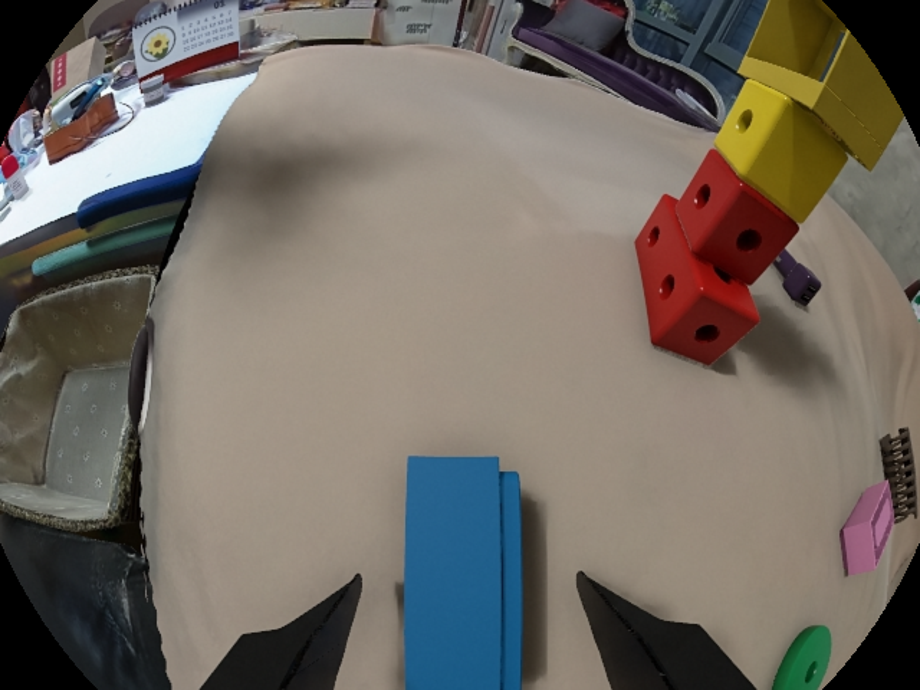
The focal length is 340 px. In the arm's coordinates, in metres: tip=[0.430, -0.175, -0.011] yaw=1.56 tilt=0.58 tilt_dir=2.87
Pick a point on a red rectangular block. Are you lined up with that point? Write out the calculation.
Red rectangular block: at (713, 301)
Spot straight below the gripper: (466, 584)
Offset right in the image ≈ 0.081 m
Offset up in the image ≈ 0.076 m
Image right, in the arm's axes = (cos(yaw), sin(yaw)) = (cos(1.56), sin(1.56)) = (0.011, 1.000)
Image up, in the arm's axes = (-sin(yaw), cos(yaw)) = (-1.000, 0.011)
Move = offset right × image right + offset up × image up = 0.081 × (0.011, 1.000) + 0.076 × (-1.000, 0.011) = (-0.075, 0.082) m
New position = tip + move = (0.430, -0.175) + (-0.075, 0.082) = (0.355, -0.093) m
Length of the move = √((-0.075)² + 0.082²) = 0.111 m
Lined up (within 0.02 m)? 0.111 ≥ 0.02, so no
